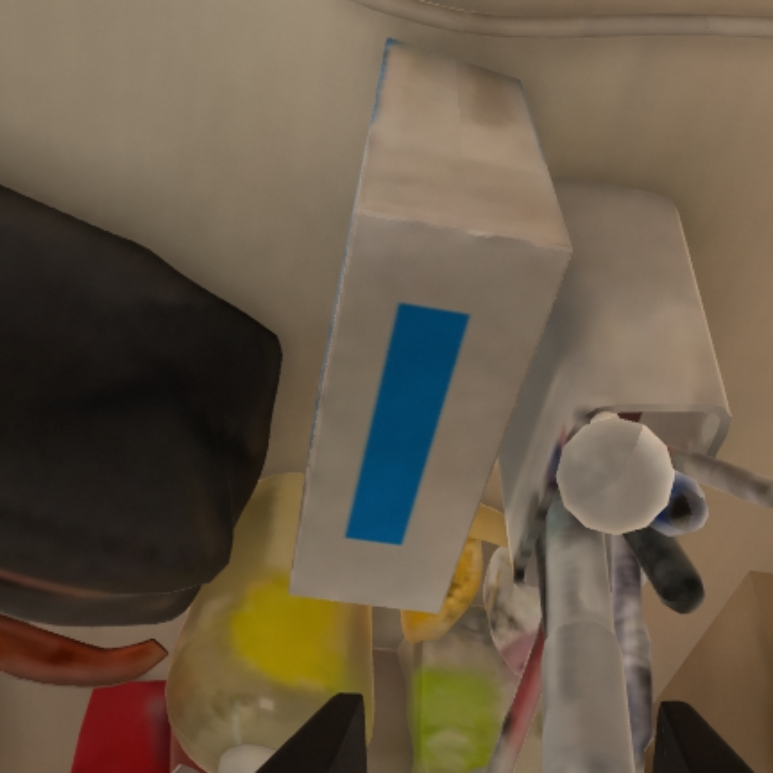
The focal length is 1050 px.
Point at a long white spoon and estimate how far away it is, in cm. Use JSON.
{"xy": [639, 478], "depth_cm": 14.6}
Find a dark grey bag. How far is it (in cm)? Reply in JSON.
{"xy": [13, 407], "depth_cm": 29.0}
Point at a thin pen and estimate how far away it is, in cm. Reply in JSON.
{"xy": [761, 496], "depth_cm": 24.6}
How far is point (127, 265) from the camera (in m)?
0.340
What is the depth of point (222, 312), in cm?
36.6
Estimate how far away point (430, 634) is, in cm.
47.1
